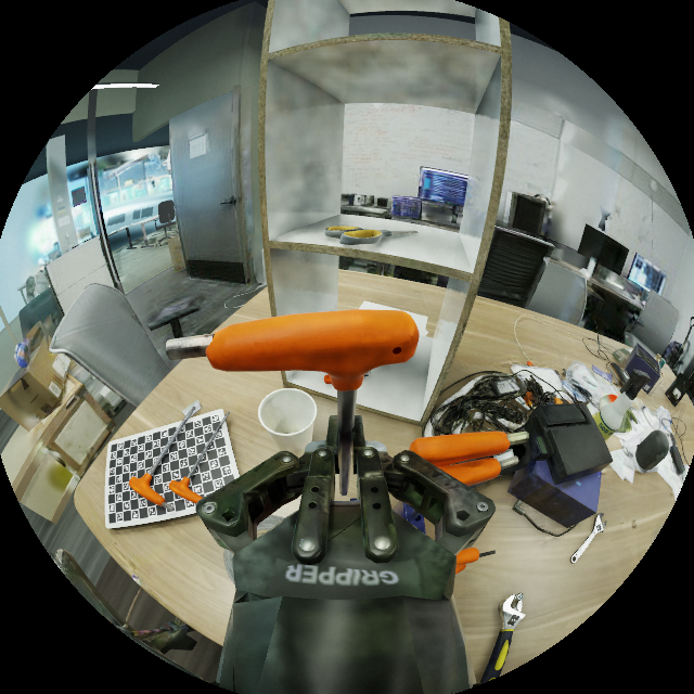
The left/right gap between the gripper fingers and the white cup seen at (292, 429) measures 10 centimetres to the left.
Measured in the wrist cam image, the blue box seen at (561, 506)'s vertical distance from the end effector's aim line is 24 centimetres down.
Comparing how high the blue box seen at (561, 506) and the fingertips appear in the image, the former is lower.
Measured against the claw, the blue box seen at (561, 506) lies right.
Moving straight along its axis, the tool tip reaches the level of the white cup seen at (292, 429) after 23 centimetres.
